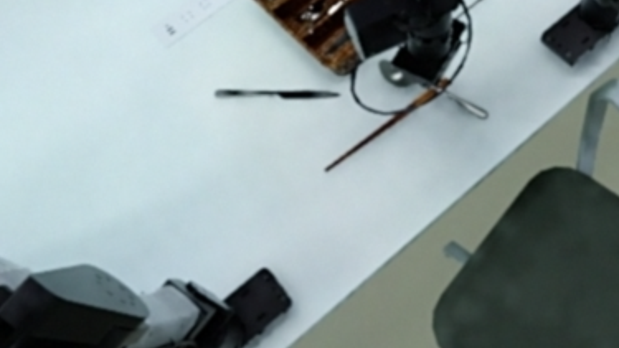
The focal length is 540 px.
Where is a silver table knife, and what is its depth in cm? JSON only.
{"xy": [218, 94], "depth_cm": 90.3}
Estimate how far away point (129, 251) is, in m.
0.821
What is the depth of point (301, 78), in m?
0.903
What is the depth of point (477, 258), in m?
1.035
